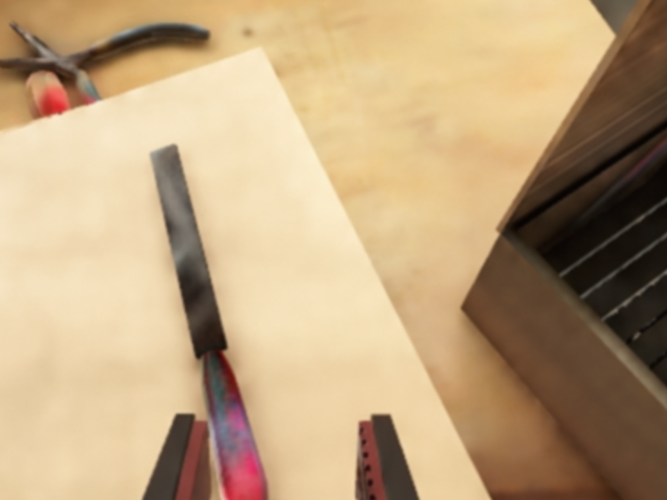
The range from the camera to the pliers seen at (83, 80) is 389 mm.
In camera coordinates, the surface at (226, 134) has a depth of 281 mm.
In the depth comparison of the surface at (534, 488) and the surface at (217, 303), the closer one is the surface at (217, 303).
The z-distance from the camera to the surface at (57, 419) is 225 mm.
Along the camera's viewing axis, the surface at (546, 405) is 310 mm out.
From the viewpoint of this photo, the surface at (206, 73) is 297 mm away.
